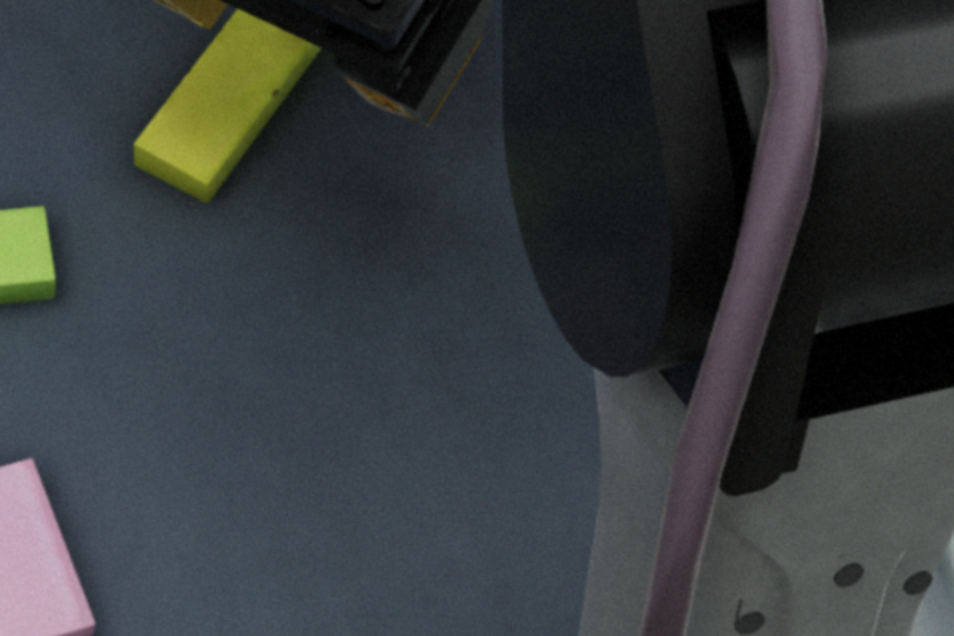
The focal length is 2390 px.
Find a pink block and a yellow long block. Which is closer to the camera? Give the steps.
Pink block: pixel (13, 531), depth ≈ 74.0 cm
Yellow long block: pixel (231, 115), depth ≈ 82.3 cm
Comparison: 74.0 < 82.3
Closer: pink block
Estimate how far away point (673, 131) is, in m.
0.336
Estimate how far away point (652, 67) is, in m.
0.335
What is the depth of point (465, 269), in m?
0.810
